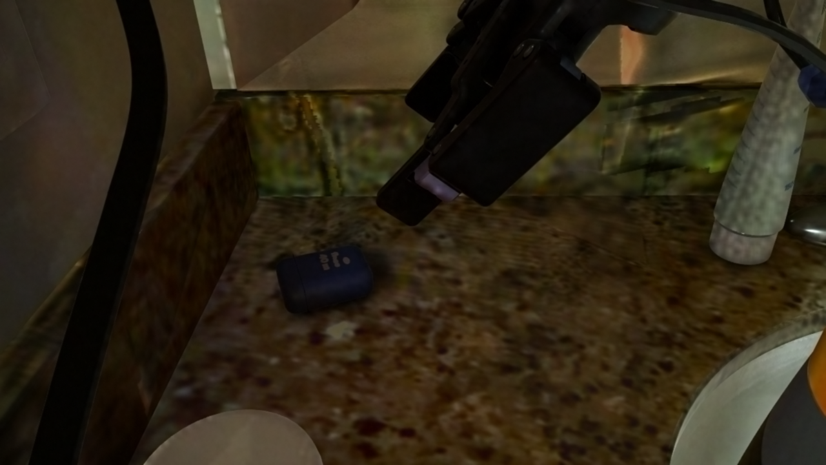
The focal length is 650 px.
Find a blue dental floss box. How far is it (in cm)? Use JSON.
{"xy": [316, 275], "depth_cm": 37.2}
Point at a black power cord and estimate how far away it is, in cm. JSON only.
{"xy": [75, 356], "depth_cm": 12.9}
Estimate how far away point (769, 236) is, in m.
0.38
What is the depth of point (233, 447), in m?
0.10
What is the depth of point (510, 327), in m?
0.35
